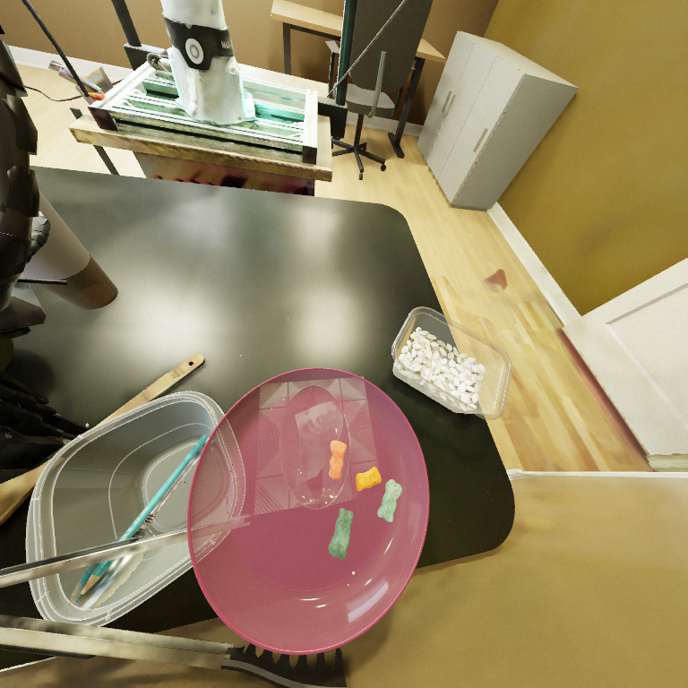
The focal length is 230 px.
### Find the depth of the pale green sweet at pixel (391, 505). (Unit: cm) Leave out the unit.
19.3

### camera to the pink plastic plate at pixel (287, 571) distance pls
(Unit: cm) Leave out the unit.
16.9

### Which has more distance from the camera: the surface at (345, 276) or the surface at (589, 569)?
surface at (345, 276)

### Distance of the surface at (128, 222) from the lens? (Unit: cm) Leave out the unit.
47.7

